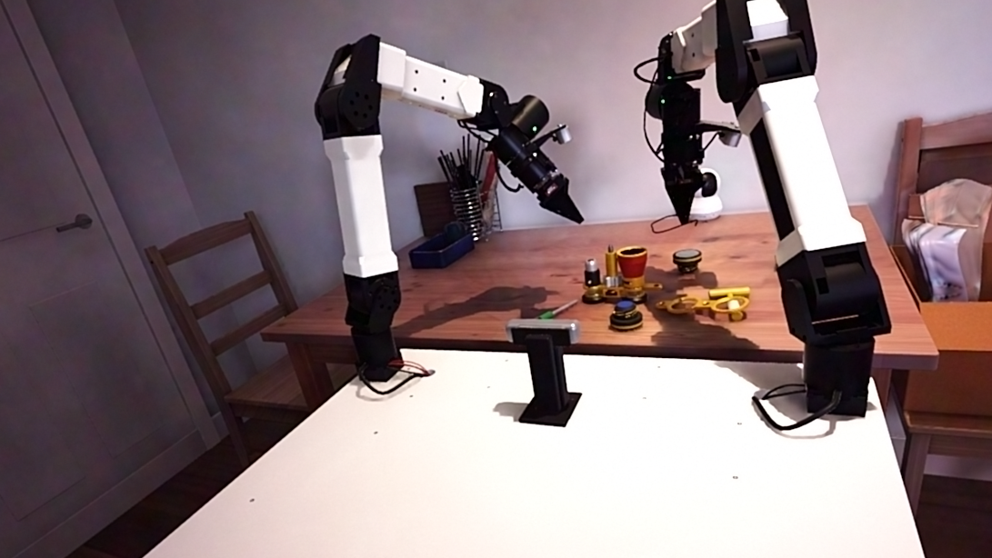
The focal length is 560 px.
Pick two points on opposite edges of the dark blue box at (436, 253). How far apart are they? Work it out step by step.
Real size ≈ 19.3 cm
Opposite edges: (412, 268), (472, 233)
Size in the image = sqrt((472 - 412)^2 + (268 - 233)^2) = 69 px
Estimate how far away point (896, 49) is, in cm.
114.4
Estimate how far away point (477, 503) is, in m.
0.569
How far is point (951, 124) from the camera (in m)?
1.144
